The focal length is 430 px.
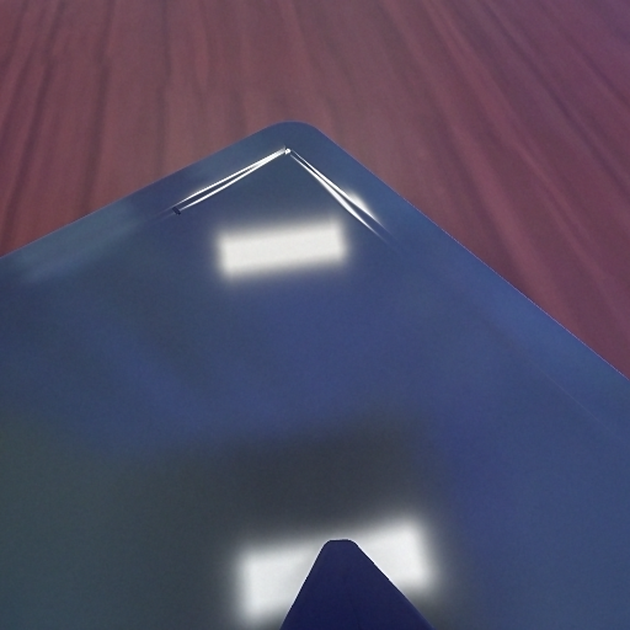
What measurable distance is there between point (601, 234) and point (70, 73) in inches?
10.02

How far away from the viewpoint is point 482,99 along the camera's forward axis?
20.4cm

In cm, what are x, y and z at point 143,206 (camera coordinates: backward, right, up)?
(-11.6, -4.6, 2.9)

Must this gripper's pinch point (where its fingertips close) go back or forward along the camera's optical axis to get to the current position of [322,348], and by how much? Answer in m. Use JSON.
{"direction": "forward", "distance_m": 0.028}

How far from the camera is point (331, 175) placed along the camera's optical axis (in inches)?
4.79

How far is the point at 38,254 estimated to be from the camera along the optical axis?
0.354 feet

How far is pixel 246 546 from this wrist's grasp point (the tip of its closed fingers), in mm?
18

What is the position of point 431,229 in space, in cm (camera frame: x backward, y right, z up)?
(-11.1, 3.0, 2.2)

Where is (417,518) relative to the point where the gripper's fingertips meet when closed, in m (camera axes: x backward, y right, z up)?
(-0.011, 0.015, 0.004)

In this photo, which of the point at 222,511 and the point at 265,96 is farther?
the point at 265,96

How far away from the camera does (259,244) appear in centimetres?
11.0

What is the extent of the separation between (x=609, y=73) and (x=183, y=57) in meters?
0.216

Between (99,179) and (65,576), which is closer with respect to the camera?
(65,576)

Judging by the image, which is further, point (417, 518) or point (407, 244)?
point (407, 244)

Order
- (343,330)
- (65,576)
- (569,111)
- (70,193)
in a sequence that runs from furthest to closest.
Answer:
(569,111) > (70,193) > (343,330) > (65,576)

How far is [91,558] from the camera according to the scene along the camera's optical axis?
7.5 centimetres

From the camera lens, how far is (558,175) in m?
0.178

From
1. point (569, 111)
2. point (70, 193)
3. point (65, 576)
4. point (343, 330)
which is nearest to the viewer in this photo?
point (65, 576)

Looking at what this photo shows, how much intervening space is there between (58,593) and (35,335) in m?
0.053

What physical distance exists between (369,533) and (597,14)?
0.308 metres

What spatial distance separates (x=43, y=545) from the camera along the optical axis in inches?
2.98

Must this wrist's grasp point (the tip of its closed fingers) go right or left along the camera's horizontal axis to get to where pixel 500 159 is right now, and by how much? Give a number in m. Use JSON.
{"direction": "right", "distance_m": 0.075}

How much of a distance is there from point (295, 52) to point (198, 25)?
6.2cm

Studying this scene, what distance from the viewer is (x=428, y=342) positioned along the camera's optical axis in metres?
0.095

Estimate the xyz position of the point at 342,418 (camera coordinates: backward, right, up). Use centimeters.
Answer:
(-8.7, 0.6, -2.1)

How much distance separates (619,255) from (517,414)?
0.351ft

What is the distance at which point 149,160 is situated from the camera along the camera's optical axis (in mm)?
184
